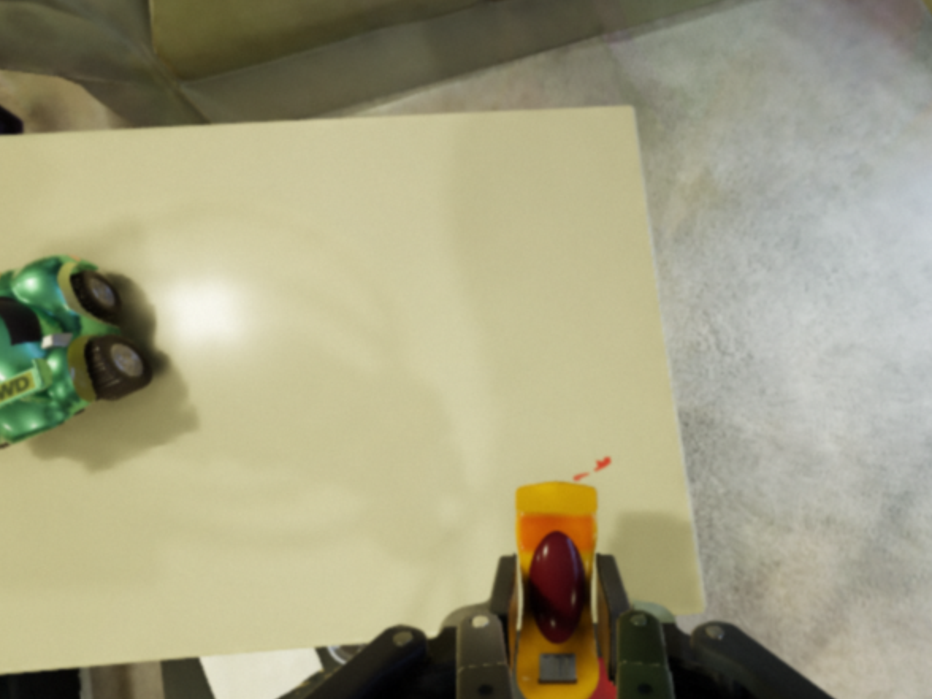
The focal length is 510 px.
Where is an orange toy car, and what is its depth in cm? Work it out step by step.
Position in the image: (553, 661)
Edge pixels: (523, 595), (590, 594)
Size in the image = √((590 − 523)² + (595 − 594)²) = 67 px
Real size ≈ 2.3 cm
Depth = focal length × real size ÷ size in the image = 510 × 2.3 ÷ 67 = 17.5 cm
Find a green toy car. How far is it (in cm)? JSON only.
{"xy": [10, 373], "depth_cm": 20.1}
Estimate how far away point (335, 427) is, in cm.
23.8
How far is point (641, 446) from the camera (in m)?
0.239
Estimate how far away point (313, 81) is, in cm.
140.2
